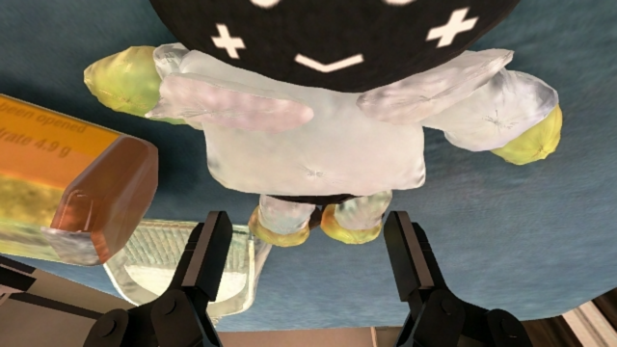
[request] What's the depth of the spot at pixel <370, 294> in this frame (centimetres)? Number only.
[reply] 33.5
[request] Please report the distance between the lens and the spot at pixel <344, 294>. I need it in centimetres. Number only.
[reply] 33.6
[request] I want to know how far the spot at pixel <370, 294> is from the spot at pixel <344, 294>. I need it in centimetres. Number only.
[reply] 3.9
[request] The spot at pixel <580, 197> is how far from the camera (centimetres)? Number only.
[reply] 16.6
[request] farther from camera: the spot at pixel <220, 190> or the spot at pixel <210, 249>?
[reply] spot at pixel <220, 190>
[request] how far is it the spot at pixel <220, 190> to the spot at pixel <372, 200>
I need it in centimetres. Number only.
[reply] 11.1
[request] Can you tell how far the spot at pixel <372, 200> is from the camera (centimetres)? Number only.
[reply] 11.8
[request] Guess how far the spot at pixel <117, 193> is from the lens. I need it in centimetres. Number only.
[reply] 10.0
